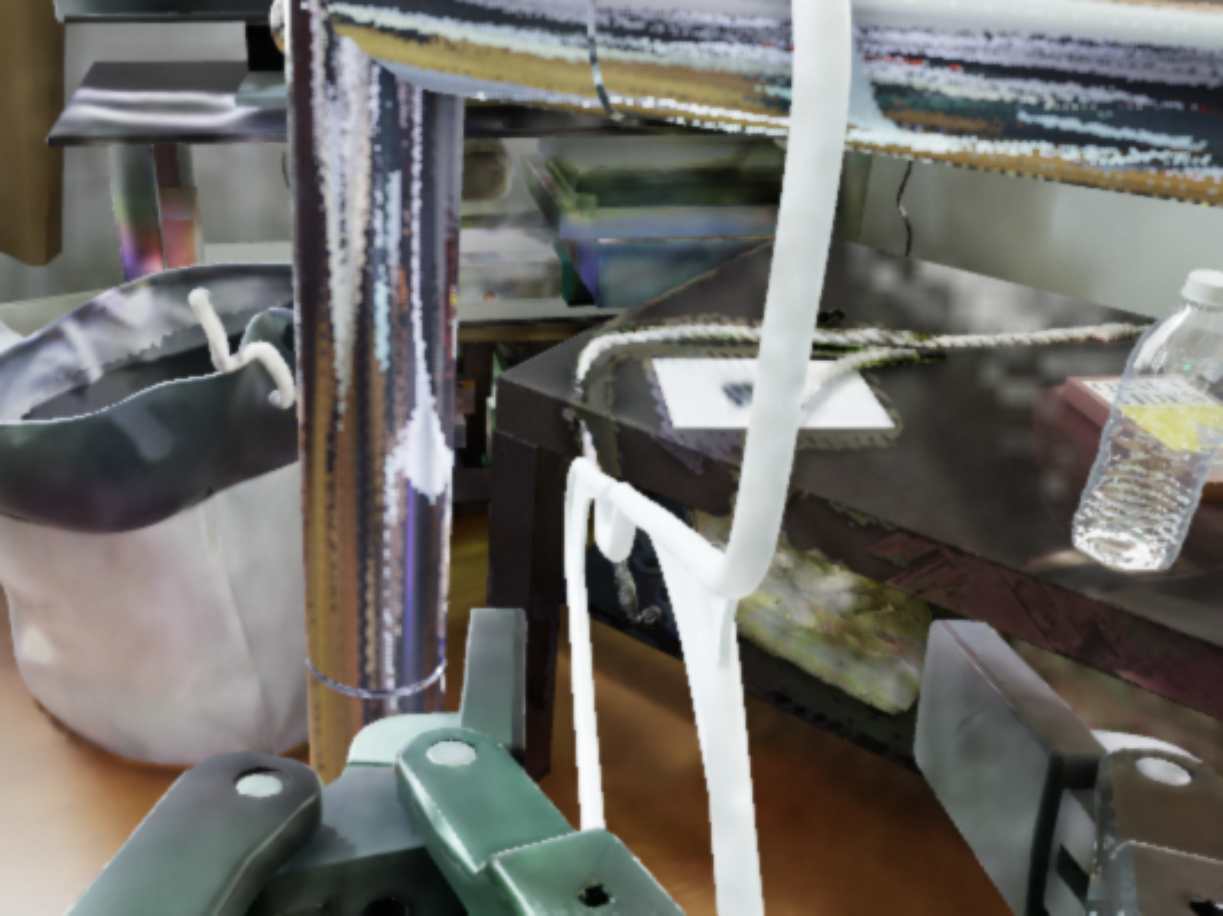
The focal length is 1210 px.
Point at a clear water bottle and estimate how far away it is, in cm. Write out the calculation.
Location: (1148, 425)
Opposite edges: (1117, 571), (1206, 305)
Apparent size = √((1206 - 1117)² + (571 - 305)²) = 280 px
Actual size ≈ 17.9 cm
Depth = focal length × actual size / apparent size = 1210 × 17.9 / 280 = 77.4 cm
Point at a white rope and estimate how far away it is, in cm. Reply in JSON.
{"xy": [909, 336], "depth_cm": 110.2}
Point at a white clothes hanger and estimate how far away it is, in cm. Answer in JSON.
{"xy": [700, 611], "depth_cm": 19.1}
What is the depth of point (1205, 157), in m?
0.13
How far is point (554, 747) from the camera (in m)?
1.26
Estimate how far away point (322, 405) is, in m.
0.20
